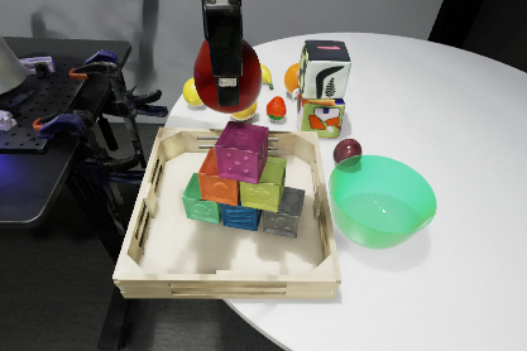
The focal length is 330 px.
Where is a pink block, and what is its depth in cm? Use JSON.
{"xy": [234, 150], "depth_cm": 39.7}
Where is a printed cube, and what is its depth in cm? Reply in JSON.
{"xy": [320, 82], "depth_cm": 58.0}
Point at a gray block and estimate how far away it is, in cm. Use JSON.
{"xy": [277, 224], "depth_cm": 49.5}
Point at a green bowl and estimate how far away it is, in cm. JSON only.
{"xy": [394, 210], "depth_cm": 54.4}
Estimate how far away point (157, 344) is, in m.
1.124
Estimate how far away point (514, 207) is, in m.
0.581
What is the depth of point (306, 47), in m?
0.580
